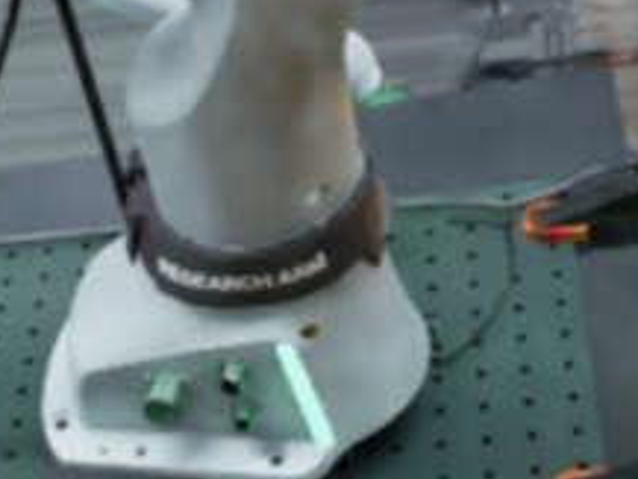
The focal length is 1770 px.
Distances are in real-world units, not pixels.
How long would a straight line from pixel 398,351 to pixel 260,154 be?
174 millimetres
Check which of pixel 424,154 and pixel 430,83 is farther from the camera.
pixel 430,83
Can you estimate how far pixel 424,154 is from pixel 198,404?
317 millimetres
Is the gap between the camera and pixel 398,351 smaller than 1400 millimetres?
yes
